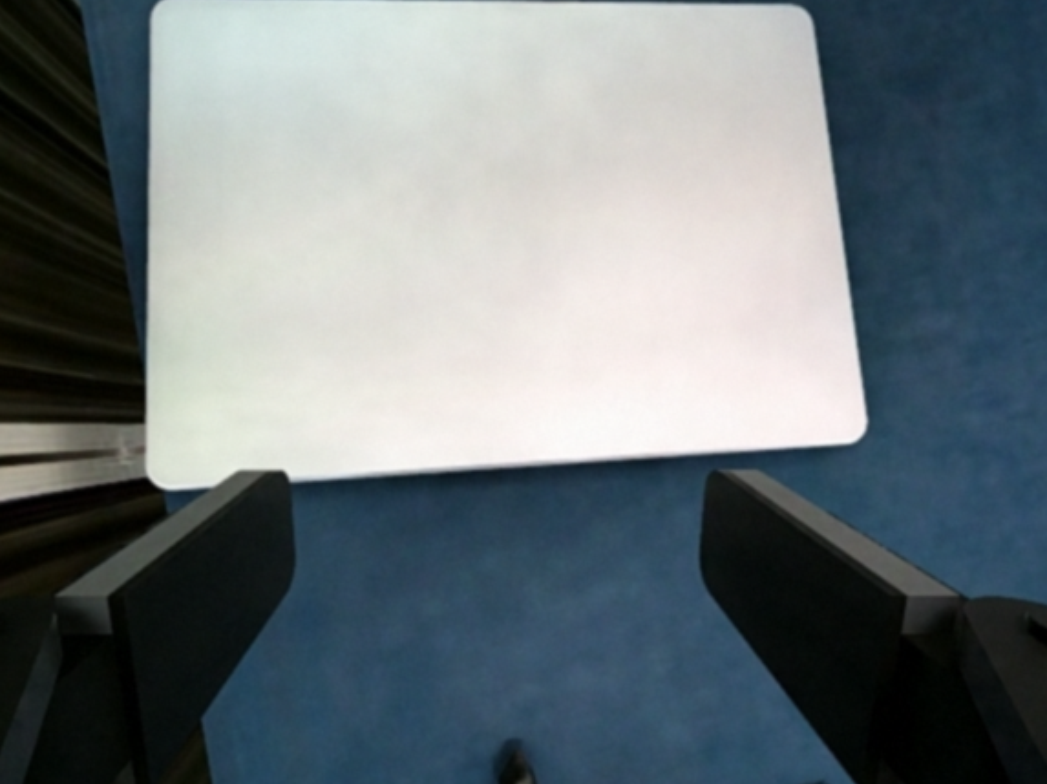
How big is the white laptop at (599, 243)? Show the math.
Real size ≈ 29.2 cm
Opposite edges: (148, 243), (842, 243)
Size in pixels = 842 - 148 = 694 px
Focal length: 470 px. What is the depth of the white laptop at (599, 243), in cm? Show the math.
Distance = focal length * real size / size in pixels = 470 * 29.2 / 694 = 19.8 cm
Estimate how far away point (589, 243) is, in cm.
20.0
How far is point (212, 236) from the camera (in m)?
0.188
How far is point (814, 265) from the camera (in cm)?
20.7
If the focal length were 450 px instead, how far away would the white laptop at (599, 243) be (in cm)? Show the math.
Distance = focal length * real size / size in pixels = 450 * 29.2 / 694 = 18.9 cm
